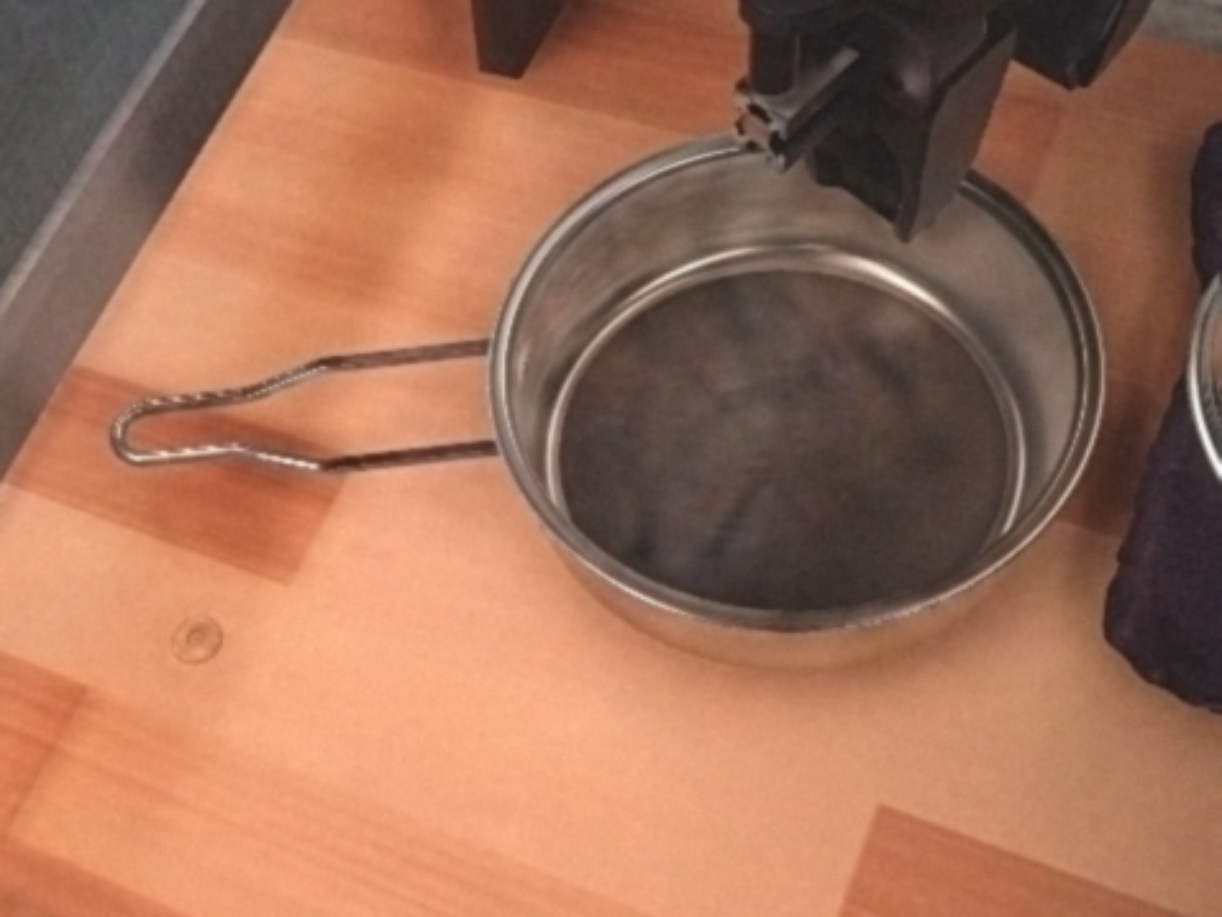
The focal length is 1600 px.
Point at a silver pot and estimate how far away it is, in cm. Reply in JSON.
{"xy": [851, 439], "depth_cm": 28.0}
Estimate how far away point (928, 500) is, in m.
0.272
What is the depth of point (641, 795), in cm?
25.9
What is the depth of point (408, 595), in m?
0.281
